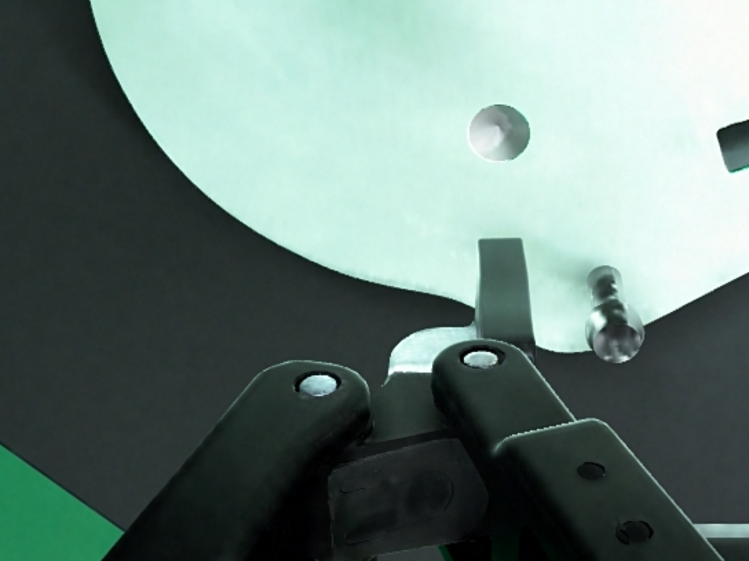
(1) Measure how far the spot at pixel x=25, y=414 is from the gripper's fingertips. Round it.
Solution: 20 centimetres
